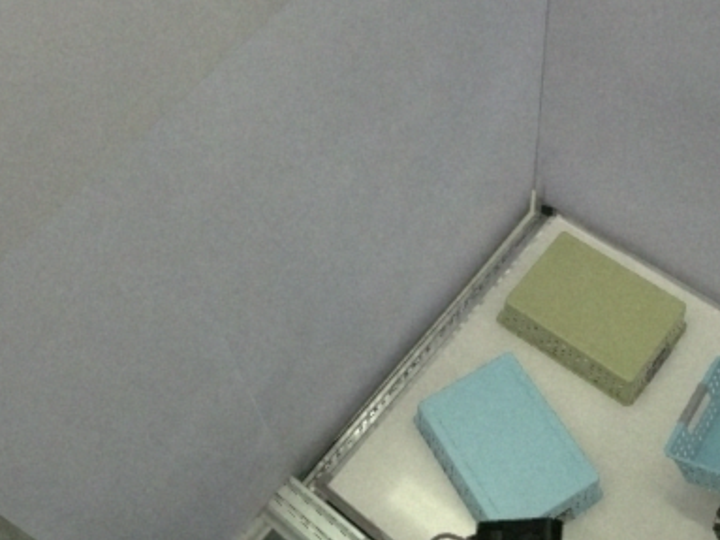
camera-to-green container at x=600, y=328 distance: 161 centimetres
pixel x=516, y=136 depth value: 162 centimetres
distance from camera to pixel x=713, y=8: 121 centimetres
